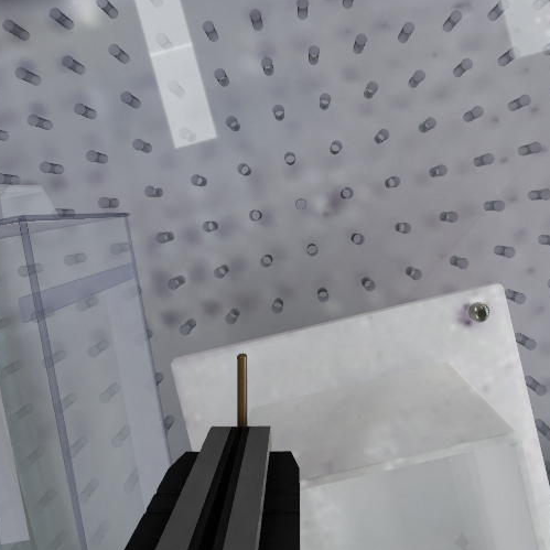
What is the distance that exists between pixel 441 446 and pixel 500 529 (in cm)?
7.6

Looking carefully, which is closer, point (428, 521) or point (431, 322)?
point (431, 322)

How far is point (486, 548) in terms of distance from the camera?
7.02 inches

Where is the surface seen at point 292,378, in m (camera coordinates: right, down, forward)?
(0.011, 0.050, 0.176)

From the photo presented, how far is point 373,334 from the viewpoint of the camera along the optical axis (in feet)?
0.548

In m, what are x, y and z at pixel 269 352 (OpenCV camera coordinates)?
(-0.001, 0.037, 0.174)

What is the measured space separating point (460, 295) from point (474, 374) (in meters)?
0.041

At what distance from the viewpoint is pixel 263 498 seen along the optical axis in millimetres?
72

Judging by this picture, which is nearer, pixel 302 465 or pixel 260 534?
pixel 260 534

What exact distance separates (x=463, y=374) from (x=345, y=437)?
0.075 m

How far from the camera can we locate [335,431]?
0.475 ft

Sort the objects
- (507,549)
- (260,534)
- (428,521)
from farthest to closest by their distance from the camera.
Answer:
(428,521) > (507,549) > (260,534)

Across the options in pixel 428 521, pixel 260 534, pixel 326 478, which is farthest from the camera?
pixel 428 521

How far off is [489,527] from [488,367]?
74 millimetres

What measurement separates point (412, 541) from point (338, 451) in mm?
99

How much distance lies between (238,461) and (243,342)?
0.102 metres

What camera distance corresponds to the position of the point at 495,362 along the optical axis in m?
0.164

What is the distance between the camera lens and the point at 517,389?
0.166 m

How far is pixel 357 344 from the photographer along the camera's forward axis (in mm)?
169

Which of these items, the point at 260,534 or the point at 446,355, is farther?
the point at 446,355

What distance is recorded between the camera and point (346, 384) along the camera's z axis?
0.174m

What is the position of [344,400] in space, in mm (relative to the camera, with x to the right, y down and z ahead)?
(35, 57, 163)

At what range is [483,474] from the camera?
0.158 meters
